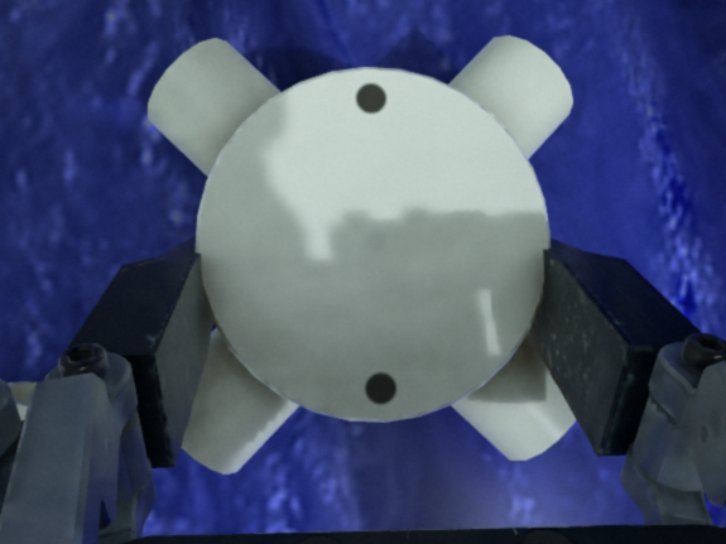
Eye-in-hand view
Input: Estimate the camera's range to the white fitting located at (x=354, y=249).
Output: 106 mm.
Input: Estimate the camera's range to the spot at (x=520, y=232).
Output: 108 mm.
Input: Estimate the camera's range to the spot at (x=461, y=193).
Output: 108 mm.
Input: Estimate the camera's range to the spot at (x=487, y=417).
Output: 120 mm.
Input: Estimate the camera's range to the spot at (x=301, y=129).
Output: 106 mm.
